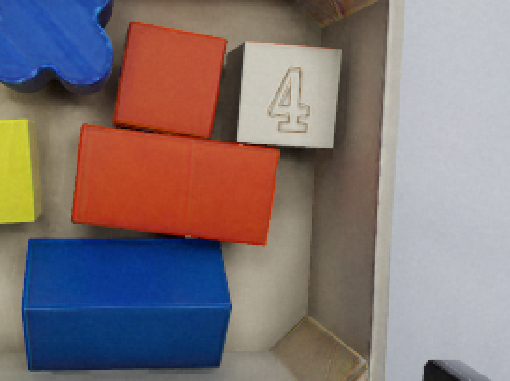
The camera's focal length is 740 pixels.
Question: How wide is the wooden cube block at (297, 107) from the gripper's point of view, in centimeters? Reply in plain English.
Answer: The estimated width of the wooden cube block at (297, 107) is 3.6 cm.

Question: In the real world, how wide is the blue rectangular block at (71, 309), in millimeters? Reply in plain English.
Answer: The width of the blue rectangular block at (71, 309) is 40 mm.

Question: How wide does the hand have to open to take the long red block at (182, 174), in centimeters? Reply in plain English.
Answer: To fit around the long red block at (182, 174), the fingers should spread 2.9 cm.

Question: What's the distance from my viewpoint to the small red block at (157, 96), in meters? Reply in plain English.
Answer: The small red block at (157, 96) sits 0.212 m from the camera.

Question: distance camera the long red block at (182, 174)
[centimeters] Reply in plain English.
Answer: The depth of the long red block at (182, 174) is 21.6 cm.

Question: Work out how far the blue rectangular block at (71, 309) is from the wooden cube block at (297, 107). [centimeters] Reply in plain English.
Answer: The wooden cube block at (297, 107) lies at a distance from the blue rectangular block at (71, 309) of about 8.7 cm.

